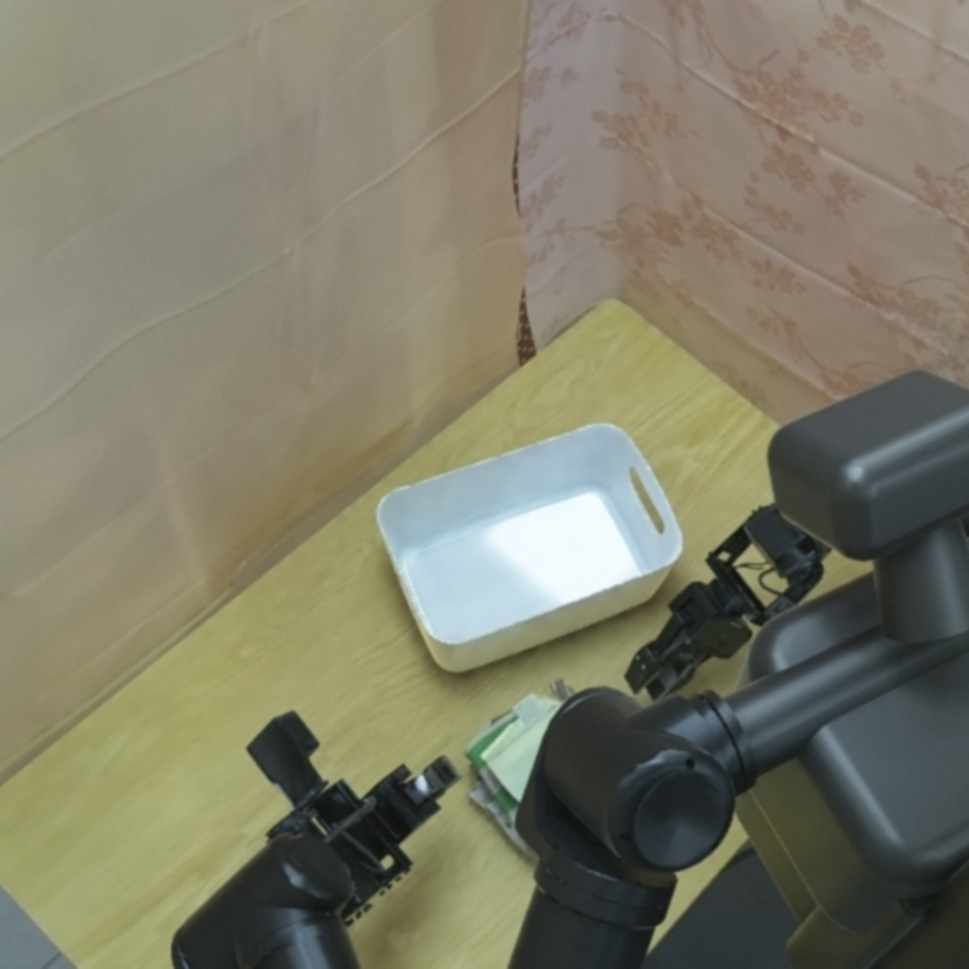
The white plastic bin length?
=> 0.32 m
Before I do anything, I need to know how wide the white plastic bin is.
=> 0.22 m
